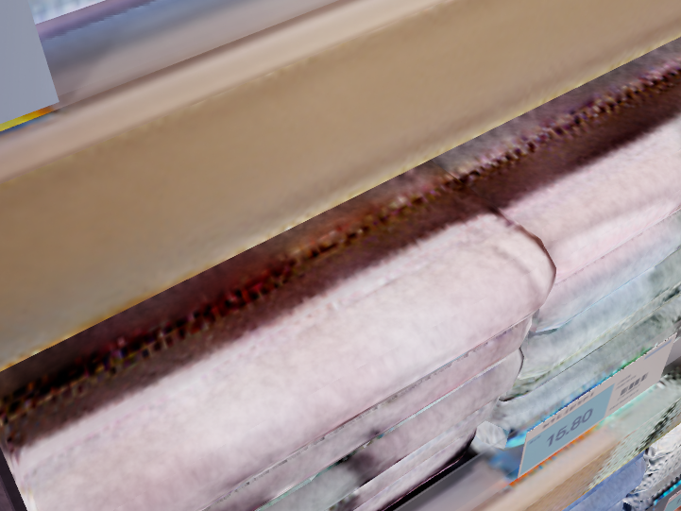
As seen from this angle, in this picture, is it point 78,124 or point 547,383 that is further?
point 547,383

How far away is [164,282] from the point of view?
14.8 centimetres

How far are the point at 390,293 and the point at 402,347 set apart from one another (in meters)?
0.021

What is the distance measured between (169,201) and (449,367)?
168 mm

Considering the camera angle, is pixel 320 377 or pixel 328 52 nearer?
pixel 328 52

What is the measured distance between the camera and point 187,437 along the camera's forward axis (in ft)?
0.756

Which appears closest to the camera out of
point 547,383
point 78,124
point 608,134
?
point 78,124

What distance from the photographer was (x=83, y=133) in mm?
124

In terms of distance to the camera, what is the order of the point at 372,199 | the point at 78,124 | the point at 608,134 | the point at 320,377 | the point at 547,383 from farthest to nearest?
the point at 547,383, the point at 608,134, the point at 372,199, the point at 320,377, the point at 78,124

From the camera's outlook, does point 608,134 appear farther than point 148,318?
Yes

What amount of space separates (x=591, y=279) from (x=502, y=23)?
181 millimetres

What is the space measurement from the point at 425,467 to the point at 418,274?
120 mm

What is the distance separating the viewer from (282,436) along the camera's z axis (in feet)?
0.778

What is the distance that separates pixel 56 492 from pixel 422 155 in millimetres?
138

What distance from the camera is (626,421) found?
0.405m

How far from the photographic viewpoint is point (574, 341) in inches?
13.33

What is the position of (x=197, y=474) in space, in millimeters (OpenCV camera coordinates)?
(-40, 62, 227)

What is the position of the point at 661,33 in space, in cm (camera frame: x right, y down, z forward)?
(7.7, -5.3, 20.1)

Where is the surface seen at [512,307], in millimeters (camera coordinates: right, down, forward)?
(56, 17, 272)

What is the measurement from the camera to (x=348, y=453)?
0.910ft

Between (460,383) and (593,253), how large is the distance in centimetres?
7.1

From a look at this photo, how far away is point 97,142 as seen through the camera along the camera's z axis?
12.2 centimetres

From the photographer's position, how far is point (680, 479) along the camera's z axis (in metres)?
0.654
